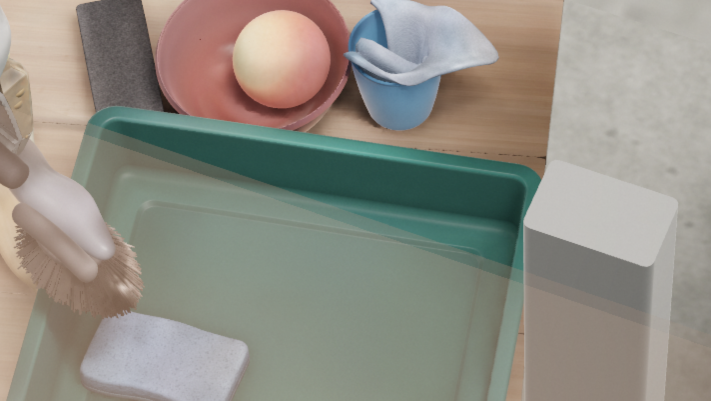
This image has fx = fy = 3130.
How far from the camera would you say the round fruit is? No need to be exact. Around 2.3 m.
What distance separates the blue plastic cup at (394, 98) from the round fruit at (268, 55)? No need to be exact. Around 0.1 m.
